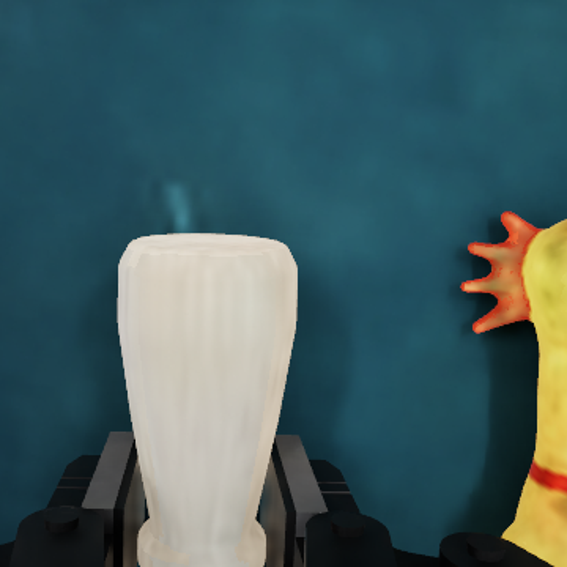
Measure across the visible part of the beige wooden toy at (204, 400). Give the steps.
Actual size ≈ 2.6 cm
Edges: (129, 400), (281, 400)
Size in pixels = 281 − 129 = 152 px
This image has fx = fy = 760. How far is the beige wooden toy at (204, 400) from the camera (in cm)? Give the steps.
Distance = focal length × actual size ÷ size in pixels = 760 × 2.6 ÷ 152 = 13.0 cm
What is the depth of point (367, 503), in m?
0.17
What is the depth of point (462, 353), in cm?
16.2
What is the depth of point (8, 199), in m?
0.15
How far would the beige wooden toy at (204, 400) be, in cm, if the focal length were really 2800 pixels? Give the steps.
Distance = focal length × actual size ÷ size in pixels = 2800 × 2.6 ÷ 152 = 47.9 cm
